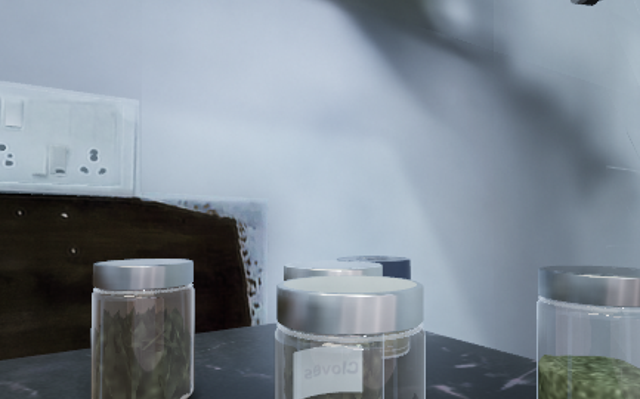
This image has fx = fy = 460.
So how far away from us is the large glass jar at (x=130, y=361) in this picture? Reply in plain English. Looking through the camera, the large glass jar at (x=130, y=361) is about 0.352 m away.
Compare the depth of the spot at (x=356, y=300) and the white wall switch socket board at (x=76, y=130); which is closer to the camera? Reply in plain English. Checking the spot at (x=356, y=300) against the white wall switch socket board at (x=76, y=130), the one with less depth is the spot at (x=356, y=300).
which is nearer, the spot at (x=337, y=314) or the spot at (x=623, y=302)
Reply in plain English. Out of the spot at (x=337, y=314) and the spot at (x=623, y=302), closest to the camera is the spot at (x=337, y=314).
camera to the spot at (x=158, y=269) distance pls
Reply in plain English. The spot at (x=158, y=269) is at a depth of 0.364 m.
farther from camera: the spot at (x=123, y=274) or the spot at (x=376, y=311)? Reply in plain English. Of the spot at (x=123, y=274) and the spot at (x=376, y=311), the one sitting further away is the spot at (x=123, y=274).
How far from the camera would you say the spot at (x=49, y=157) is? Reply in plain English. The range from the camera to the spot at (x=49, y=157) is 0.676 m.
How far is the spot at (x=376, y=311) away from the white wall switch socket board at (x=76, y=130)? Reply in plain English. Going straight from the spot at (x=376, y=311) to the white wall switch socket board at (x=76, y=130) covers 0.639 m.
